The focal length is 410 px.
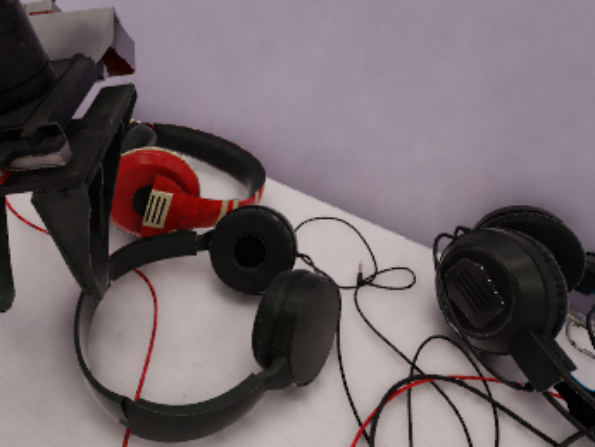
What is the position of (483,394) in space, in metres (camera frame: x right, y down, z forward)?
(0.137, 0.122, 0.329)

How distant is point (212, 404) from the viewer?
0.808 ft

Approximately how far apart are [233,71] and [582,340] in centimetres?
47.9

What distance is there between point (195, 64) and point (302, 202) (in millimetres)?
236

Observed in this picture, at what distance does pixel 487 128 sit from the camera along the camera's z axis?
412mm

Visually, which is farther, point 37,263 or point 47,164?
point 37,263

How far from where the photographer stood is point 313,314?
284 millimetres

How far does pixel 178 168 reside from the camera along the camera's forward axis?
36.5 centimetres

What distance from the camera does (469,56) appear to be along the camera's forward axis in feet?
1.259

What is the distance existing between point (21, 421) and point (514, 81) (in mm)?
454

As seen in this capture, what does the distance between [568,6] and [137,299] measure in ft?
1.420

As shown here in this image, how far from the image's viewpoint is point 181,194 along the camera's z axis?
1.183 feet

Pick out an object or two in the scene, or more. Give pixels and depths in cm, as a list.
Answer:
- black headphones (292,306): 27.1 cm

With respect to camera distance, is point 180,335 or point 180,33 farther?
point 180,33

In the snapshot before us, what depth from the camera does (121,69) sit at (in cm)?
27.4

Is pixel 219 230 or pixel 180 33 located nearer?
pixel 219 230

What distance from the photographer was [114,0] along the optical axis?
53.1 centimetres

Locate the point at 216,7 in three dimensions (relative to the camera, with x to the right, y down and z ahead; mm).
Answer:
(-102, -271, 480)
